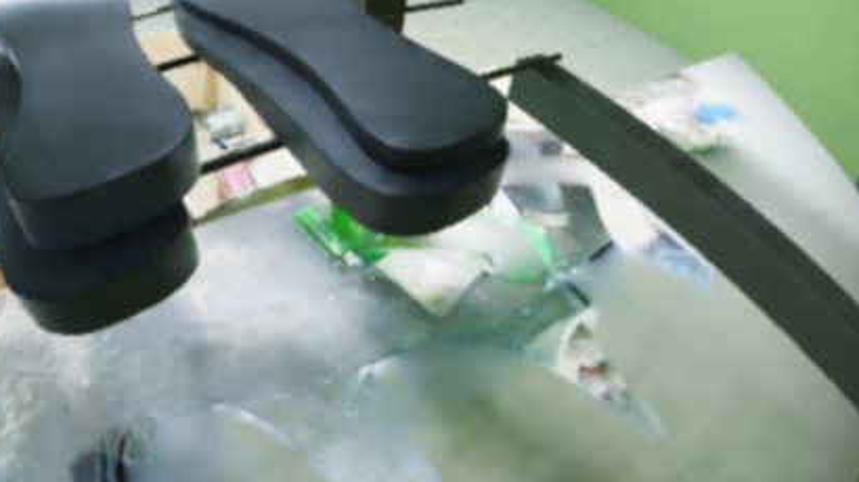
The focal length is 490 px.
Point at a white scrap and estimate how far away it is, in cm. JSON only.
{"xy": [415, 273], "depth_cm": 44.0}
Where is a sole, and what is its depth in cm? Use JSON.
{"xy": [68, 183], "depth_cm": 10.9}
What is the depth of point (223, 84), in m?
1.04
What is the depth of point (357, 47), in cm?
20.2
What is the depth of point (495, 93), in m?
0.18
